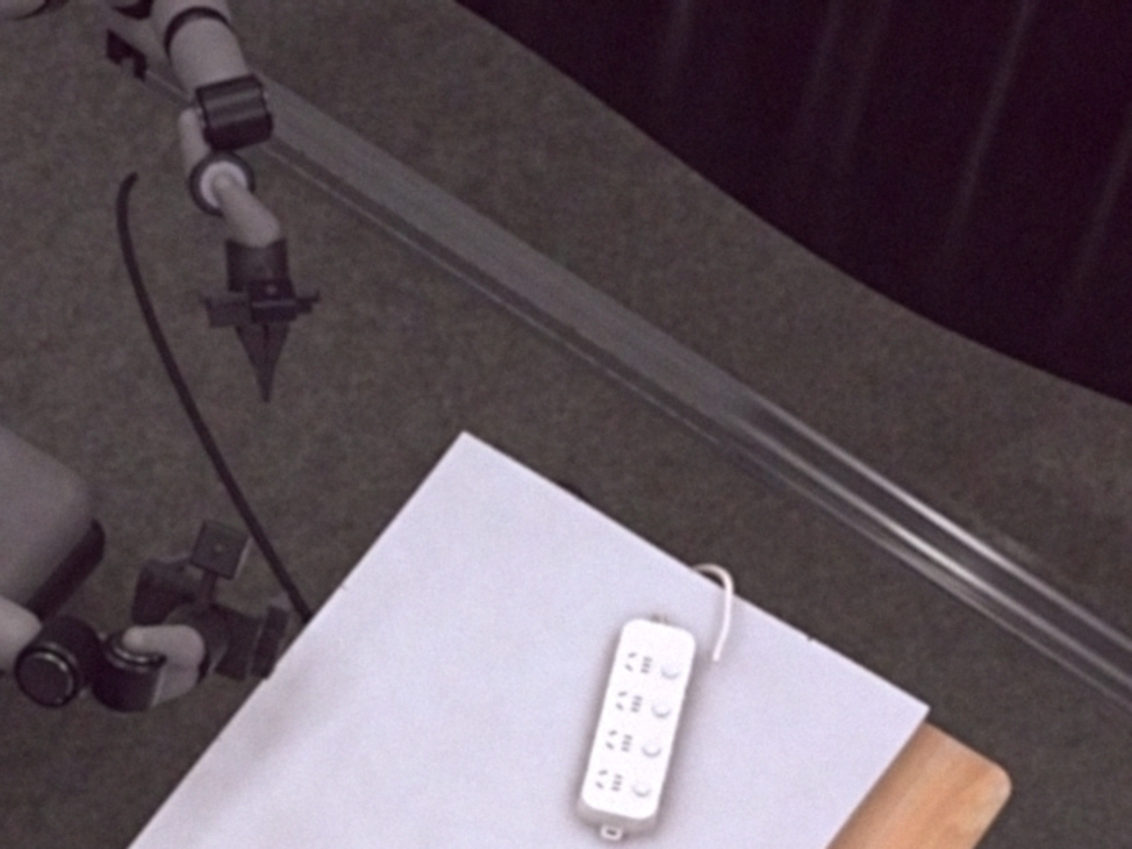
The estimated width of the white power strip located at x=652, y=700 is 0.07 meters.
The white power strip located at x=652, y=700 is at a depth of 4.49 meters.
